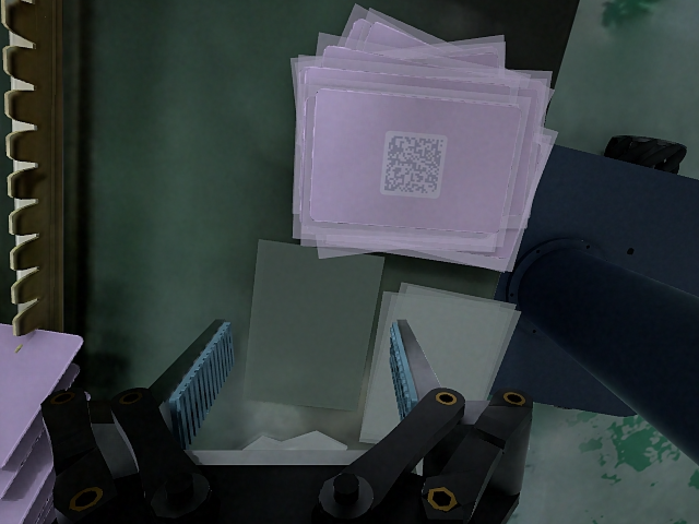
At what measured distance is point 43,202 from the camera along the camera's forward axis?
0.16m

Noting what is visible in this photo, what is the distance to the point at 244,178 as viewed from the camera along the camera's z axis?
0.19 metres

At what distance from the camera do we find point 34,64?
14.0 cm

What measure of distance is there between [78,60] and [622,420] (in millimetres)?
1450

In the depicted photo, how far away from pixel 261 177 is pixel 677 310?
48.5cm

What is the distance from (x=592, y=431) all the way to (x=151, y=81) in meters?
1.39

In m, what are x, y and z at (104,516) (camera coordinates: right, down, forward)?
(-0.051, 0.053, 0.082)

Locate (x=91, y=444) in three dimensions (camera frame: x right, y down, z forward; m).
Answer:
(-0.065, 0.046, 0.099)

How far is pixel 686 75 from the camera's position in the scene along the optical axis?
0.90 m

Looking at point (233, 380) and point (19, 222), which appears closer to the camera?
point (19, 222)

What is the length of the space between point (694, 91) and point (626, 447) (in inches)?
38.81

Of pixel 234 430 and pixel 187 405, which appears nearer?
pixel 187 405

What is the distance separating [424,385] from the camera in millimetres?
133

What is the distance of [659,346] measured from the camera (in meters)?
0.42

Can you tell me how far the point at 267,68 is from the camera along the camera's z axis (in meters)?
0.17

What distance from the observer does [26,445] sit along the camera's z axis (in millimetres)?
145

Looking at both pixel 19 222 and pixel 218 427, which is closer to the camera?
pixel 19 222
